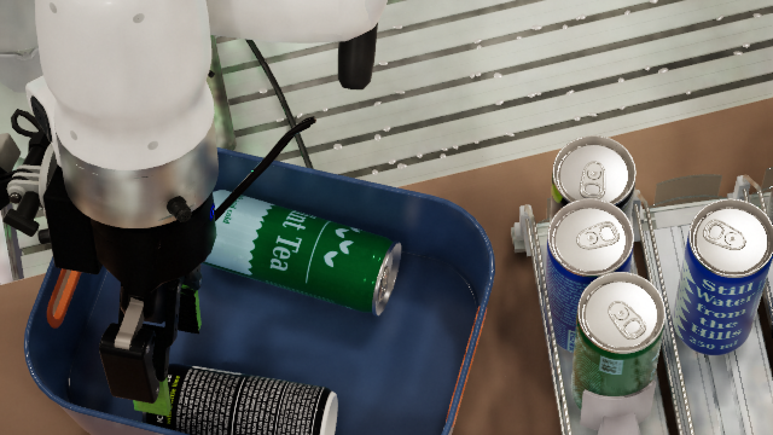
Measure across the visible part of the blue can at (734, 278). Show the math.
True size ≈ 5.2 cm
Opposite edges: (681, 268), (764, 285)
Apparent size = √((764 − 681)² + (285 − 268)²) = 85 px
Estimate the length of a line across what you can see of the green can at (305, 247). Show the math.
True size ≈ 5.2 cm
Opposite edges: (293, 291), (315, 216)
Apparent size = √((315 − 293)² + (291 − 216)²) = 78 px
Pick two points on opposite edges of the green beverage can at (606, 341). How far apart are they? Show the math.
True size ≈ 5.2 cm
Opposite edges: (575, 339), (660, 345)
Apparent size = √((660 − 575)² + (345 − 339)²) = 85 px
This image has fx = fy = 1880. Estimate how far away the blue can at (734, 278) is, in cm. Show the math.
Depth = focal length × true size / apparent size = 1880 × 5.2 / 85 = 115.0 cm
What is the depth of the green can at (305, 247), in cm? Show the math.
Depth = focal length × true size / apparent size = 1880 × 5.2 / 78 = 125.3 cm
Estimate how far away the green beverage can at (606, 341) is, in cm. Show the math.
Depth = focal length × true size / apparent size = 1880 × 5.2 / 85 = 115.0 cm
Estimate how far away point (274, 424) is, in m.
1.192
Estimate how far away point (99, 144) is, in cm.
100.4
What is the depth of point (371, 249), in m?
1.241
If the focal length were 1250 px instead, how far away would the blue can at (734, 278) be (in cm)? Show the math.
Depth = focal length × true size / apparent size = 1250 × 5.2 / 85 = 76.5 cm
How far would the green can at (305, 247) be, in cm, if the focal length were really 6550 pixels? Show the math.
Depth = focal length × true size / apparent size = 6550 × 5.2 / 78 = 436.7 cm
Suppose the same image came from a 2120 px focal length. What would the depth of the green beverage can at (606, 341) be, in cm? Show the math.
Depth = focal length × true size / apparent size = 2120 × 5.2 / 85 = 129.7 cm
